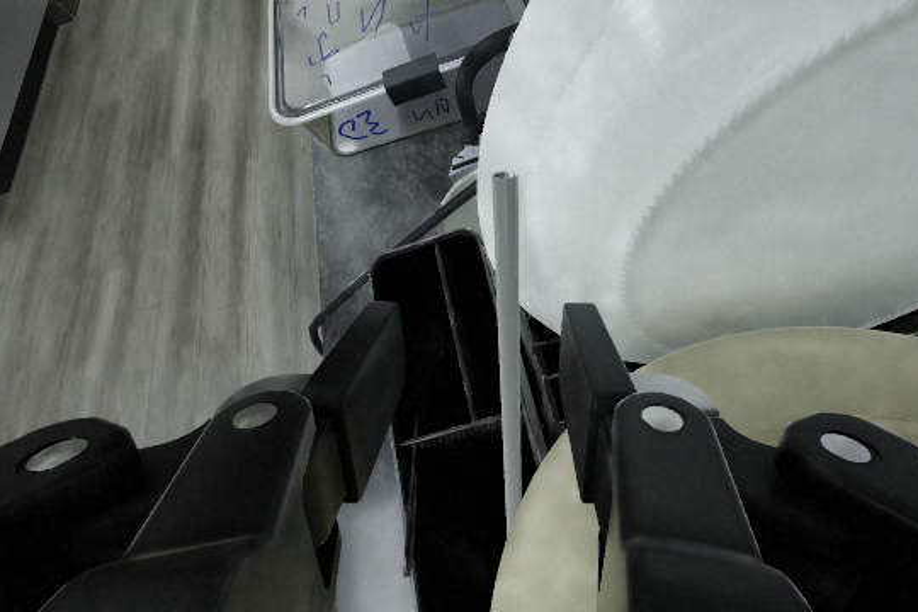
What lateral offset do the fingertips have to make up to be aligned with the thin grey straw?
0.2 inches to the right
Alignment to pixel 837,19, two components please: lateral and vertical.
2.8 inches to the right, 2.6 inches up
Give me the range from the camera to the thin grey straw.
4.7 inches
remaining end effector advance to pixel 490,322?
7.2 inches
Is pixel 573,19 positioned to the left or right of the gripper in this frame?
Right
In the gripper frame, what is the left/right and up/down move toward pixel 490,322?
0.2 inches to the left, 3.2 inches down
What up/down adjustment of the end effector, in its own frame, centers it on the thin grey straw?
1.1 inches up
